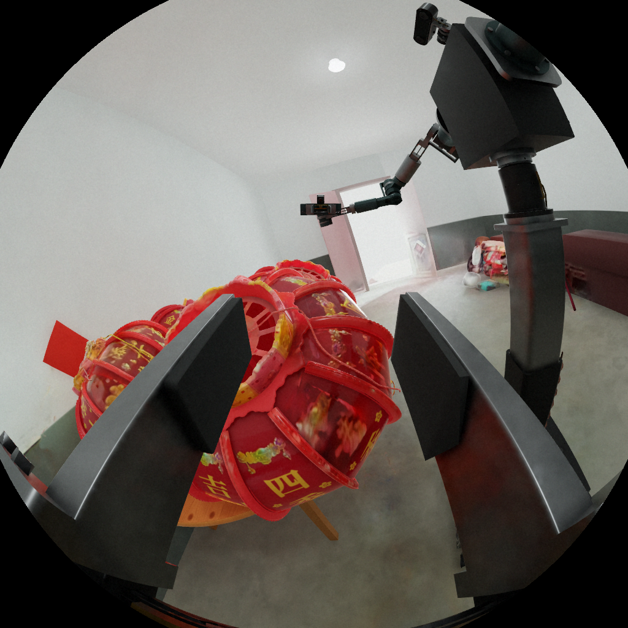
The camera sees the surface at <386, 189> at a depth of 91.7 centimetres.
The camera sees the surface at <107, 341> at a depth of 59.3 centimetres.
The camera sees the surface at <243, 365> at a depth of 7.1 centimetres.
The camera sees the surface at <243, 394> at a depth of 30.7 centimetres.
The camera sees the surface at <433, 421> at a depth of 4.2 centimetres.
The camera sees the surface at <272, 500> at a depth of 29.7 centimetres.
